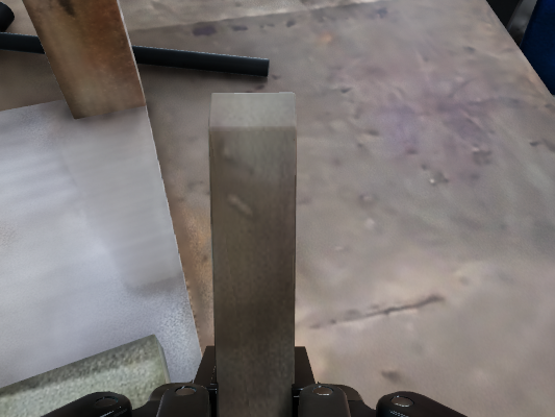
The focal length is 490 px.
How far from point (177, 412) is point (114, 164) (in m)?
0.259

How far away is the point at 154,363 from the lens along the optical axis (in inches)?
9.54

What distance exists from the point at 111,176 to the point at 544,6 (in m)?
1.638

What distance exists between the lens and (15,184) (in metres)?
0.329

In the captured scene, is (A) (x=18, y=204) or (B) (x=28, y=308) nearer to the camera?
(B) (x=28, y=308)

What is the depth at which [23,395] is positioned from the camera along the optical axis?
0.762 ft

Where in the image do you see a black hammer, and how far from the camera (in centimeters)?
(139, 51), 39.7 centimeters

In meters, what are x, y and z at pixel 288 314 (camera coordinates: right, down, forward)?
(0.003, 0.028, 0.130)

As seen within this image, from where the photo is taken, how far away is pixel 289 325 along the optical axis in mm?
131

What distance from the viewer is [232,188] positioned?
0.122 metres

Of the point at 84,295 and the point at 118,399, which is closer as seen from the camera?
the point at 118,399

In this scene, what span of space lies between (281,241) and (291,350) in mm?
31

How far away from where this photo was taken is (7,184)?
1.079 feet

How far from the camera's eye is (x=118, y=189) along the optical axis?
32.9 cm

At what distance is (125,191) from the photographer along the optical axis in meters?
0.328

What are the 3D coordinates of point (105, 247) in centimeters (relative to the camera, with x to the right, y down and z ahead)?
(-10.8, 2.5, 30.5)

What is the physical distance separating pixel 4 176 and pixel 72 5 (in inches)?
4.98

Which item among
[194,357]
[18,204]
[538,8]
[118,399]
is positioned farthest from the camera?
[538,8]
